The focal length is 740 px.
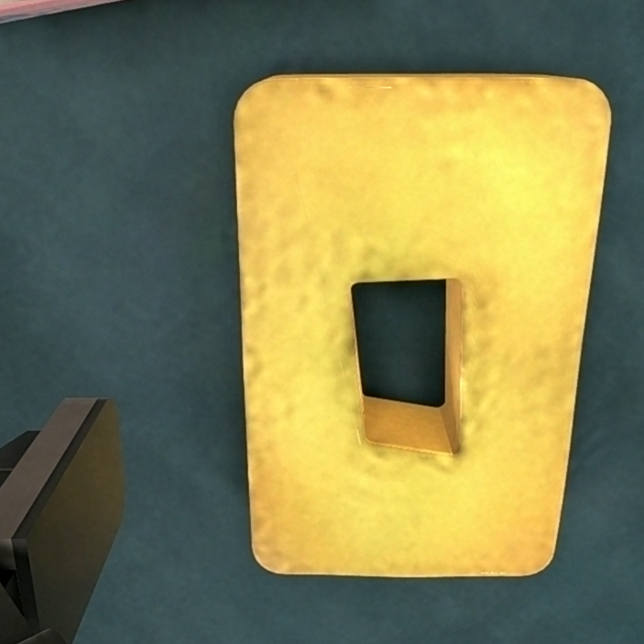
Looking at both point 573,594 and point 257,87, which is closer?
point 257,87

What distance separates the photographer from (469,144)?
0.139 meters

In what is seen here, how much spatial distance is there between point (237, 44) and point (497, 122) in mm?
58

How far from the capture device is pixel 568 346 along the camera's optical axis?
15.2 centimetres

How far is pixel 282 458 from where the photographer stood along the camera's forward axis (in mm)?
162

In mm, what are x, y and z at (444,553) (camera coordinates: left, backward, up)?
(-28, -170, -53)

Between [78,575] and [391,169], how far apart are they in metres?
0.088

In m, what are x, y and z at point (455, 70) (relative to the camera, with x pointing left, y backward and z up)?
(-0.028, -0.158, 0.053)

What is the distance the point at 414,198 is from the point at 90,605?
0.147 meters

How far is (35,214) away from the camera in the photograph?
0.170 m

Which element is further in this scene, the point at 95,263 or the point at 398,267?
the point at 95,263

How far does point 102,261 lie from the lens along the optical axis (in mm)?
174

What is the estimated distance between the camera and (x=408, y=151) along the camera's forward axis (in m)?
0.139

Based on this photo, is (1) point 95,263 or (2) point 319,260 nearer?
(2) point 319,260

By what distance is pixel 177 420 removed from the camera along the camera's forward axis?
188mm

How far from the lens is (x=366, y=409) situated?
17.6 centimetres

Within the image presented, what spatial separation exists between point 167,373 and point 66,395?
0.087 ft
